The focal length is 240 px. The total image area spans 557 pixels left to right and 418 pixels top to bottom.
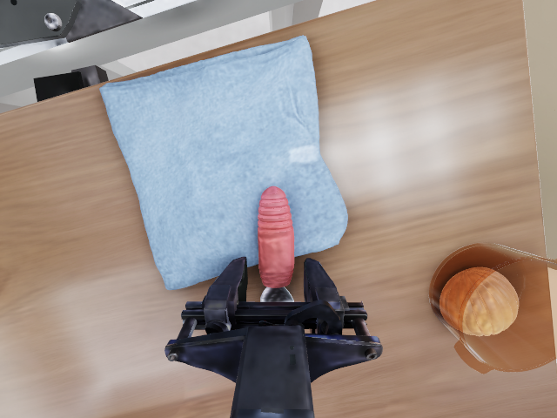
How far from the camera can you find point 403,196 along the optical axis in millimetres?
188

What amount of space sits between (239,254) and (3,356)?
0.763ft

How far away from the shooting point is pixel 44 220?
0.623ft

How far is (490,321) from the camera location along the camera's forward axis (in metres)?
0.179

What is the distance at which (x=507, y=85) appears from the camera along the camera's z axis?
0.570 feet

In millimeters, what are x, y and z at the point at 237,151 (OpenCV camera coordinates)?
(-28, -39, 165)

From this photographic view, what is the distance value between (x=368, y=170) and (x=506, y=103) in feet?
0.355

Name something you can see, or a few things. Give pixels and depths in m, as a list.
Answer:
- fork (268, 228): 0.161 m
- blue napkin (173, 127): 0.167 m

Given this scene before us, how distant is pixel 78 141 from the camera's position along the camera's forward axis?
0.589 ft

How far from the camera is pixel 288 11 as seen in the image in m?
0.357

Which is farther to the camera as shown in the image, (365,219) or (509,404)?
(509,404)

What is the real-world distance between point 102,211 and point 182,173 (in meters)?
0.079

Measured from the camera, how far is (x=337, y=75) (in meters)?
0.172

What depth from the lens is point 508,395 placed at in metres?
0.220

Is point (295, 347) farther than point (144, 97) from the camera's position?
No

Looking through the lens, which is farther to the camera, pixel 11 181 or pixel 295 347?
pixel 11 181

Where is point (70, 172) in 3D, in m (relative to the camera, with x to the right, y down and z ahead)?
(-0.156, -0.027, 0.183)

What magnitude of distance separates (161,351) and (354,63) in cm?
27.6
